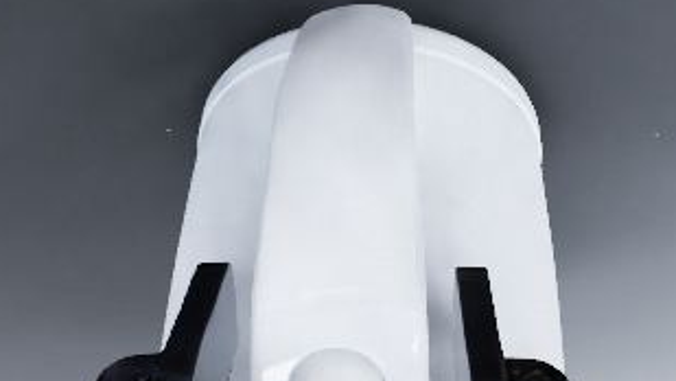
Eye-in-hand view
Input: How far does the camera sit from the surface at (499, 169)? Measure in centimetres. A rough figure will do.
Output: 20 centimetres
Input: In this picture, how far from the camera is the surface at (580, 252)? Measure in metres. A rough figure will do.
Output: 0.34 metres
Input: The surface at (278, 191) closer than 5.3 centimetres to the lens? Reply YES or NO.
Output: NO
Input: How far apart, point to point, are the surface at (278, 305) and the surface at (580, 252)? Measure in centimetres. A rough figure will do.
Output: 26 centimetres
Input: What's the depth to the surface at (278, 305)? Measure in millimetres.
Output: 114 millimetres
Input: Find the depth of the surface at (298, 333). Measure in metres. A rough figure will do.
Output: 0.11 metres
